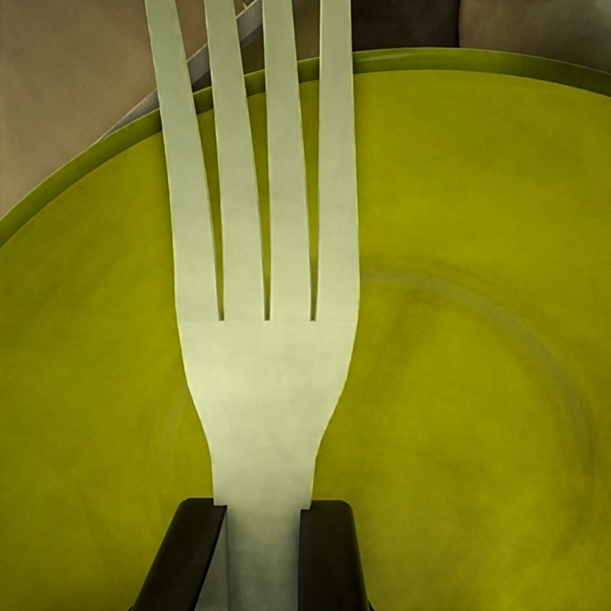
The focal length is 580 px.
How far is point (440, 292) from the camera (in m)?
0.145
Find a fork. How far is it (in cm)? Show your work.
Position in the image: (243, 363)
Edges: (175, 307), (359, 300)
Span in the image = sqrt((359 - 175)**2 + (307 - 300)**2) = 184 px
Actual span ~ 2.5 cm
Depth = focal length * actual span / span in the image = 580 * 2.5 / 184 = 7.9 cm
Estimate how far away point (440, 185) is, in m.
0.107
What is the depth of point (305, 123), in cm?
8.7
